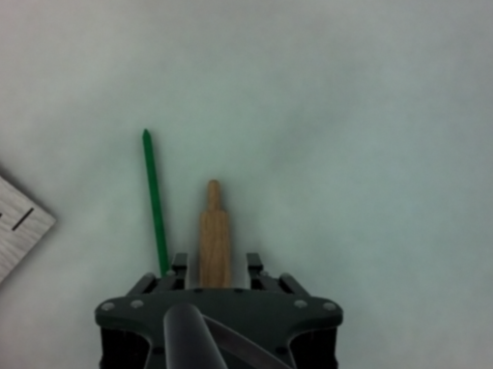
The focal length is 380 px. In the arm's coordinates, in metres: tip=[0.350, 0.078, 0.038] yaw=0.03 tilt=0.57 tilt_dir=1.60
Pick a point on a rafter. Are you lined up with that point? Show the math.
Rafter: pixel (212, 255)
Going straight down, the gripper lands at: (217, 273)
Gap right in the image: about -0.003 m
Gap up in the image: about 0.010 m
Image right, in the arm's axes = (cos(yaw), sin(yaw)) = (cos(0.03), sin(0.03)) = (1.000, 0.030)
Image up, in the arm's axes = (-sin(yaw), cos(yaw)) = (-0.030, 1.000)
Move = gap right * image right + gap up * image up = -0.003 * (1.000, 0.030) + 0.010 * (-0.030, 1.000) = (-0.003, 0.010) m
New position = tip + move = (0.350, 0.078) + (-0.003, 0.010) = (0.347, 0.088) m
Distance to move = sqrt((-0.003)^2 + 0.010^2) = 0.010 m
Lined up (within 0.02 m)? 0.010 < 0.02, so yes
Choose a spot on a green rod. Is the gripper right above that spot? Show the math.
Green rod: pixel (154, 202)
Going straight down, the gripper lands at: (217, 273)
Gap right in the image: about -0.040 m
Gap up in the image: about 0.046 m
Image right, in the arm's axes = (cos(yaw), sin(yaw)) = (cos(0.03), sin(0.03)) = (1.000, 0.030)
Image up, in the arm's axes = (-sin(yaw), cos(yaw)) = (-0.030, 1.000)
Move = gap right * image right + gap up * image up = -0.040 * (1.000, 0.030) + 0.046 * (-0.030, 1.000) = (-0.041, 0.045) m
New position = tip + move = (0.350, 0.078) + (-0.041, 0.045) = (0.309, 0.123) m
Distance to move = sqrt((-0.041)^2 + 0.045^2) = 0.061 m
Lined up (within 0.02 m)? 0.061 >= 0.02, so no
